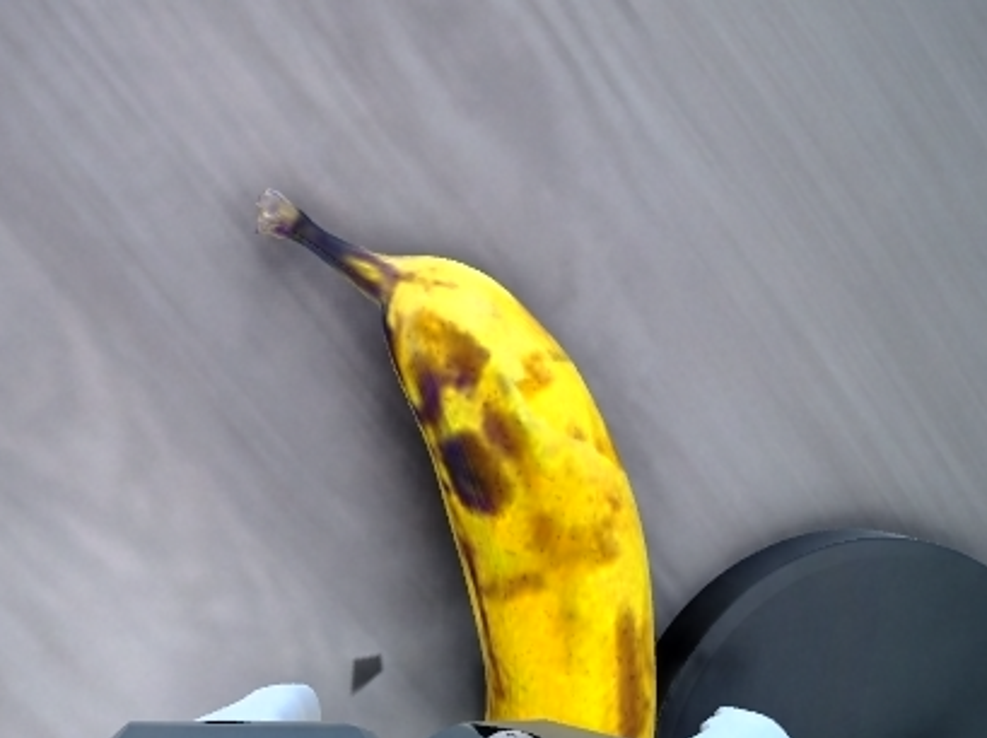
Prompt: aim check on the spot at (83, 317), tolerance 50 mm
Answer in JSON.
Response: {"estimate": false}

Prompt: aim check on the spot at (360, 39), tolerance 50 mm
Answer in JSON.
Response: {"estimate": false}

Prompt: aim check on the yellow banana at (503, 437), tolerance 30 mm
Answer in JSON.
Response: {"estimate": false}

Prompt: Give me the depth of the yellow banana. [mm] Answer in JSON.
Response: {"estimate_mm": 214}

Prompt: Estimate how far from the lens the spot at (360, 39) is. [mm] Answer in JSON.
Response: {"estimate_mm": 234}

